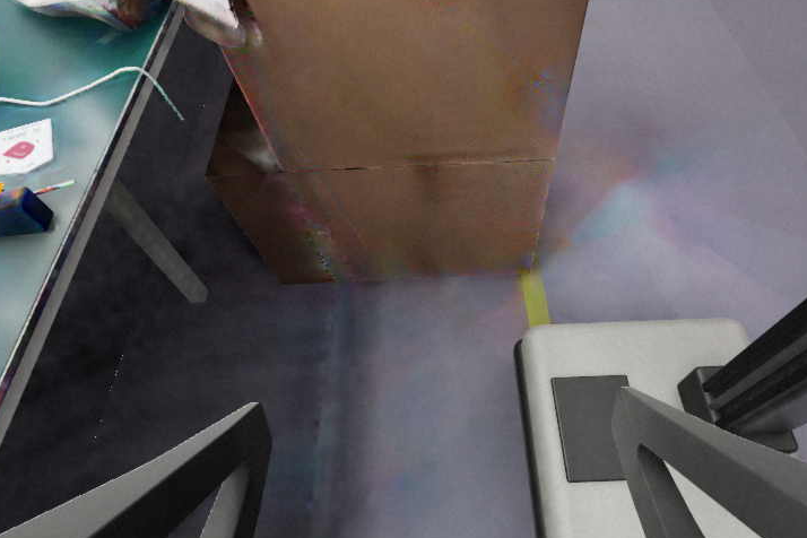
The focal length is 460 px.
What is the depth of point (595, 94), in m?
1.651
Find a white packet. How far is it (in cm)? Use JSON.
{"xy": [22, 158], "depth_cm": 43.9}
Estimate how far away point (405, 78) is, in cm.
72.9
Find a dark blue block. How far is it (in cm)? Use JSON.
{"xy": [20, 206], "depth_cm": 37.1}
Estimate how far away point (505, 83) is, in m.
0.744
